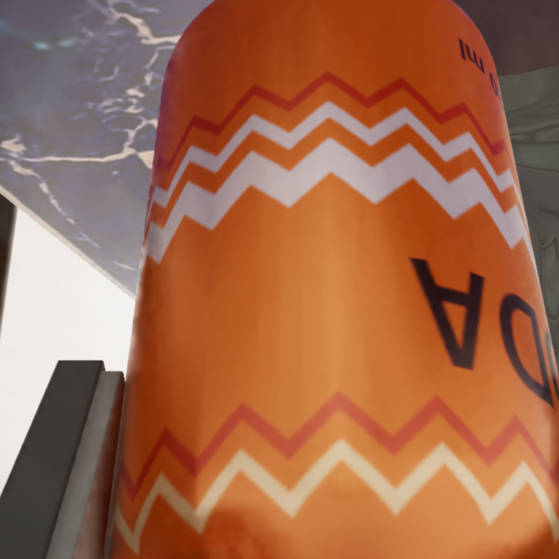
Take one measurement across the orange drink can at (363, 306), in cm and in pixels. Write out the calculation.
Physical size ≈ 5.8 cm
Edge pixels: (134, 306), (544, 306)
Size in the image = 544 − 134 = 410 px
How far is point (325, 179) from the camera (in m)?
0.12
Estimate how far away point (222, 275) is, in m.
0.11
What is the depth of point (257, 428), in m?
0.10
